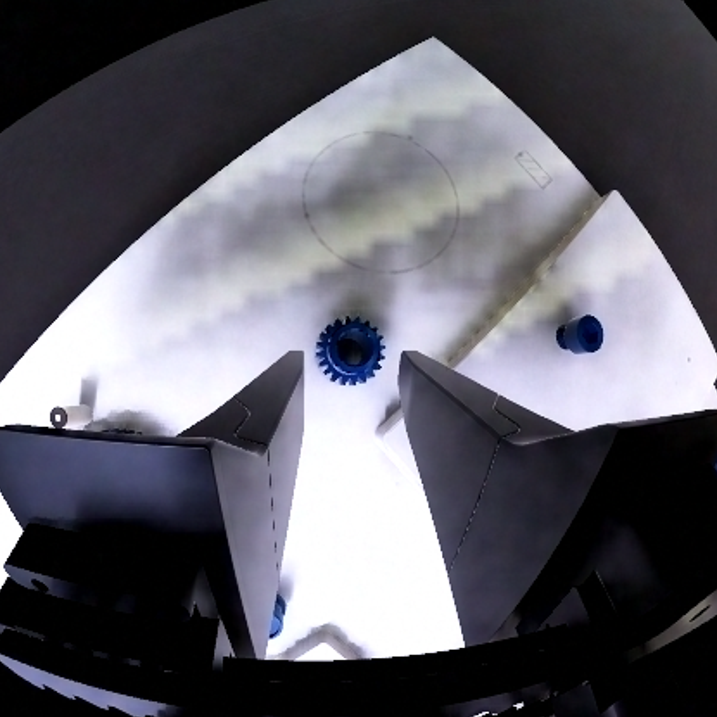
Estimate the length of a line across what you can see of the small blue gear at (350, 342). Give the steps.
Physical size ≈ 2.2 cm
Endpoints: (350, 318), (350, 384)
Size in the image = 384 - 318 = 66 px
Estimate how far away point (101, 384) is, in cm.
14.1
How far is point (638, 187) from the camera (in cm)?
15.3
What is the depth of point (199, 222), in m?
0.146
